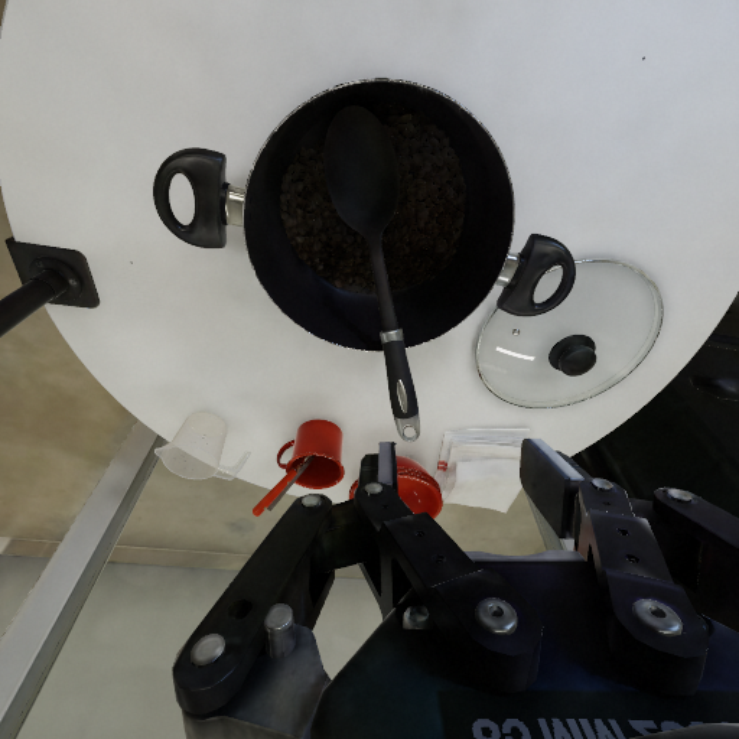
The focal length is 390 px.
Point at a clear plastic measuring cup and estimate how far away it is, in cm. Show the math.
Pixel: (182, 455)
Endpoints: (180, 428), (230, 480)
Span in pixels = √((230 - 180)² + (480 - 428)²) = 72 px
Real span ≈ 11.3 cm
Depth = focal length · real span / span in pixels = 390 · 11.3 / 72 = 61.2 cm
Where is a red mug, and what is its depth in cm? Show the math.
Pixel: (331, 466)
Endpoints: (311, 420), (311, 489)
Span in pixels = 489 - 420 = 69 px
Real span ≈ 11.2 cm
Depth = focal length · real span / span in pixels = 390 · 11.2 / 69 = 63.3 cm
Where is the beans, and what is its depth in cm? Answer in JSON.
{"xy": [414, 165], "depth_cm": 40.0}
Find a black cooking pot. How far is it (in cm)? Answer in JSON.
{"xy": [442, 300], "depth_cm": 45.5}
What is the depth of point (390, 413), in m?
0.64
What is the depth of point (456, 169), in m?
0.40
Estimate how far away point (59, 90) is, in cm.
36.7
